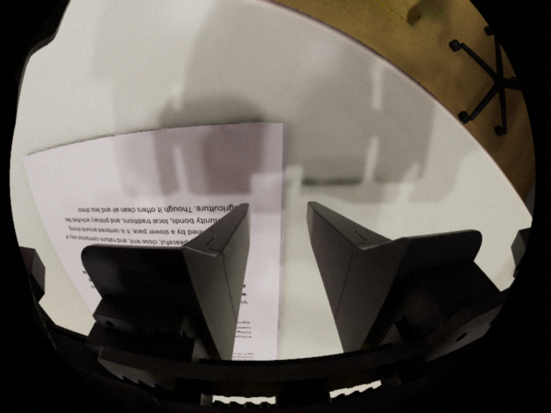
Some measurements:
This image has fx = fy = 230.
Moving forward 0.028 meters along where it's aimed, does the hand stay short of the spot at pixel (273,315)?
no

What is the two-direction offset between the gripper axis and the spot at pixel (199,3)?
left: 0.041 meters, up: 0.113 meters

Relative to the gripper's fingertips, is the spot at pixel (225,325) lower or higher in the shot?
lower

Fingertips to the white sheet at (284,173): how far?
~0.025 meters

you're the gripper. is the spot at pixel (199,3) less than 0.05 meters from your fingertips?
no

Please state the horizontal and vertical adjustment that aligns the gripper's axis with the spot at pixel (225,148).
left: 0.027 meters, up: 0.029 meters

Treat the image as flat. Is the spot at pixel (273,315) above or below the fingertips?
below

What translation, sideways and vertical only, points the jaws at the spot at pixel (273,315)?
left: 0.002 meters, down: 0.109 meters

